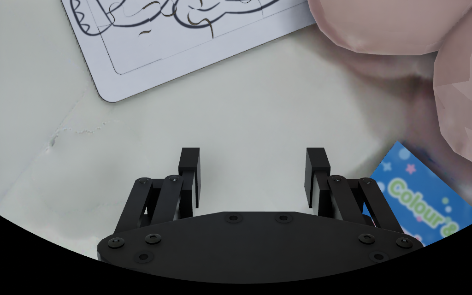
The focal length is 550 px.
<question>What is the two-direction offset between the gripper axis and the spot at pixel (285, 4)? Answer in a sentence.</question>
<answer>The sideways and vertical offset from the gripper's axis to the spot at pixel (285, 4) is 0.7 inches right and 1.8 inches up.</answer>
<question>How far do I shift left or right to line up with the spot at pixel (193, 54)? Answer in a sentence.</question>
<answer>Centering the tool tip on the spot at pixel (193, 54) calls for a sideways translation of 1.1 inches left.</answer>
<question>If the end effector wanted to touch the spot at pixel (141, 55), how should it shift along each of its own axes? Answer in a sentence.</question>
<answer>The end effector reaches the spot at pixel (141, 55) with its fingertips after moving 2.2 inches left, 0.9 inches up and 3.3 inches forward.</answer>
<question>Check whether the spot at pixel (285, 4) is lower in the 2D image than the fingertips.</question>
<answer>No.</answer>
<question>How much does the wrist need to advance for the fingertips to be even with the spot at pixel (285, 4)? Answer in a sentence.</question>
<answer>The spot at pixel (285, 4) lies ahead of the gripper tips, along the gripper axis, by 3.7 inches.</answer>
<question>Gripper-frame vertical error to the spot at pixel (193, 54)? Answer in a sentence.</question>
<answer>To bring the jaws onto the spot at pixel (193, 54) vertically in the wrist view, the gripper should travel 0.9 inches up.</answer>
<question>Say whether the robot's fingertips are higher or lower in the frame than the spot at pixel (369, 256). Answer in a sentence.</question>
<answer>In the frame, the robot's fingertips appear higher than the spot at pixel (369, 256).</answer>
